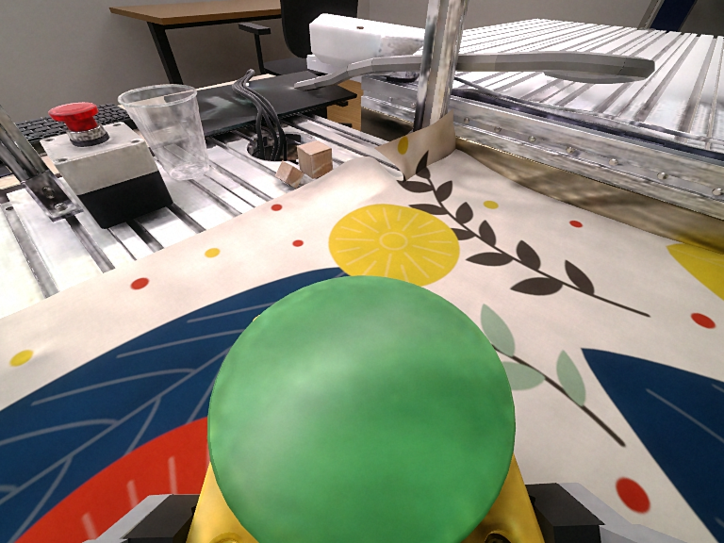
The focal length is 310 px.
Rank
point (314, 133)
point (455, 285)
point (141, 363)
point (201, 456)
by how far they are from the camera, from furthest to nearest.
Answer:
point (314, 133)
point (455, 285)
point (141, 363)
point (201, 456)

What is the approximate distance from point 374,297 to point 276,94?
1.967ft

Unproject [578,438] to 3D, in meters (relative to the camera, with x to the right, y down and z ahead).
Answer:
(0.121, 0.094, 0.173)

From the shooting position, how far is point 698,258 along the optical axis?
277 mm

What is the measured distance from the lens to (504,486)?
2.60 inches

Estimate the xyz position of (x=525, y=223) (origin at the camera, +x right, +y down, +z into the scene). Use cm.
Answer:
(16.8, -4.9, 31.7)

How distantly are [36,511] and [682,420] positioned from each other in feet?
1.130

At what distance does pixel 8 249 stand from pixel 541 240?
49.6 centimetres

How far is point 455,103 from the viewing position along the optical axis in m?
0.373

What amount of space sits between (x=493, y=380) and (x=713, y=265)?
352mm

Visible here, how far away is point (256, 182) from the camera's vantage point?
14.67 inches

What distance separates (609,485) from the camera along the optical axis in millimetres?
158

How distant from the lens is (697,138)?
279 mm

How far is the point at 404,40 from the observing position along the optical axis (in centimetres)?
38.7

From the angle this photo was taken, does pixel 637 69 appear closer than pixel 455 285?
No

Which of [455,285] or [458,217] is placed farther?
[458,217]

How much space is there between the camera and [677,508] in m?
0.151
